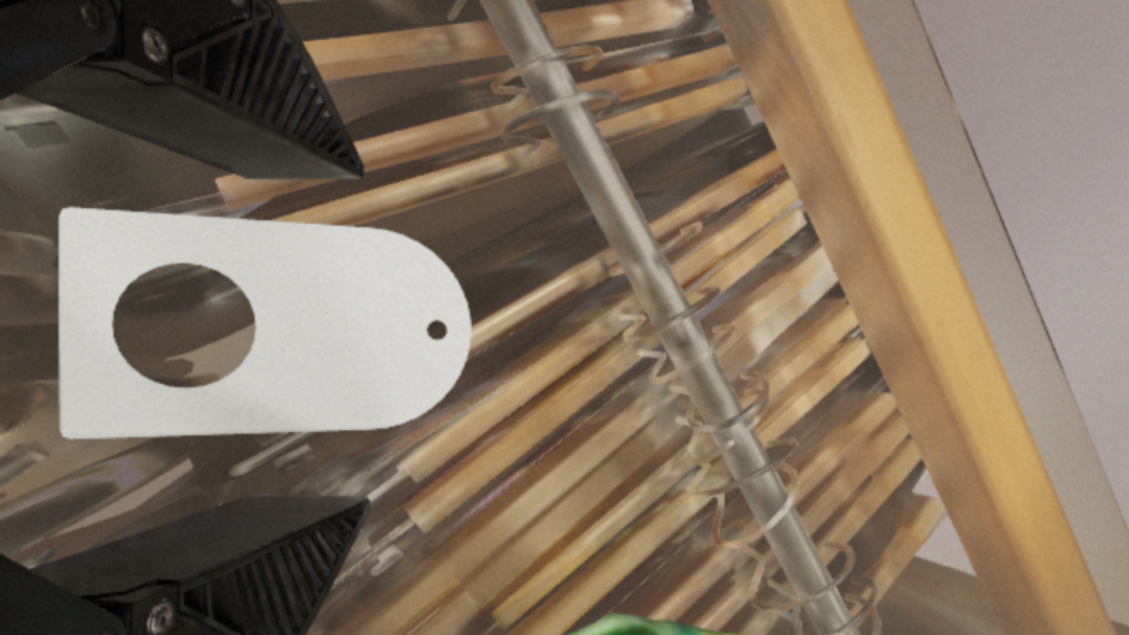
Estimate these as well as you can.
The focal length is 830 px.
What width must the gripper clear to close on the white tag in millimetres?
50 mm
